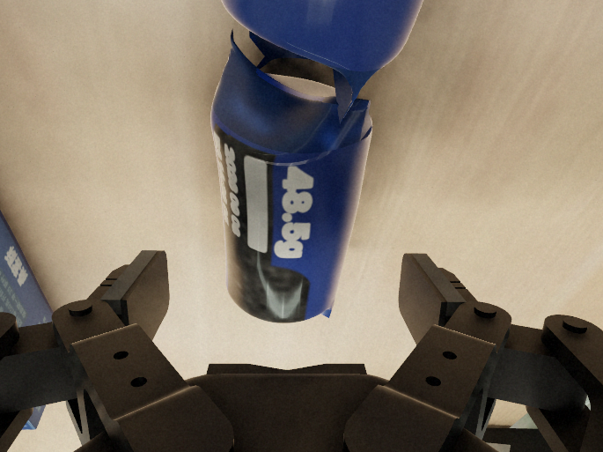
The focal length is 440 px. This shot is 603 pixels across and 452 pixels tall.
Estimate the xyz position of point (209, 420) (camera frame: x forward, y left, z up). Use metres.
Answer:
(0.060, 0.013, -0.026)

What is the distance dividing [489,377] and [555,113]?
0.108 metres

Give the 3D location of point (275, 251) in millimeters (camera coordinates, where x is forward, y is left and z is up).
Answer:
(134, 8, -8)

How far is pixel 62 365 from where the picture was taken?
0.097 metres

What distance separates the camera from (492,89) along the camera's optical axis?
146 mm

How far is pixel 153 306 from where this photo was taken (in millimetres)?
131

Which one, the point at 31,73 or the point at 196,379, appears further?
the point at 31,73

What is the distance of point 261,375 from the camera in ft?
0.270

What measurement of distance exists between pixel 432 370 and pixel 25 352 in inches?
3.29

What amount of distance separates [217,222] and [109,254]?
0.184 ft

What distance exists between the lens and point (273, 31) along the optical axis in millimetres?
89

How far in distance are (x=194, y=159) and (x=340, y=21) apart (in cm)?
9.3

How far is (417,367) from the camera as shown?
0.249 ft

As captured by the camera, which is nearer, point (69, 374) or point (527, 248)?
point (69, 374)

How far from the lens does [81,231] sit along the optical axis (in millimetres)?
190

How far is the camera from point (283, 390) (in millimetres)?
78

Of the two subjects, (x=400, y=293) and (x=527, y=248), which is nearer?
(x=400, y=293)
